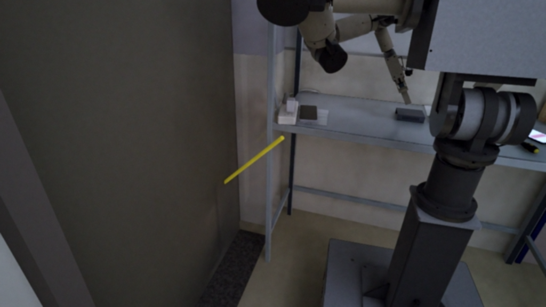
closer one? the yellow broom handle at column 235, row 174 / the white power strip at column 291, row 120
white power strip

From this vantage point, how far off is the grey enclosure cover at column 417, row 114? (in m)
1.120

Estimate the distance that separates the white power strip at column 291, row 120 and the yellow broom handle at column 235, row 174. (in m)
0.343

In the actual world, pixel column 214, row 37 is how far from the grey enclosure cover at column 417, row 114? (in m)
0.780

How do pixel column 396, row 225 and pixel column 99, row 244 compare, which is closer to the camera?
pixel column 99, row 244

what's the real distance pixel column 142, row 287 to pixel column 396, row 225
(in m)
1.302

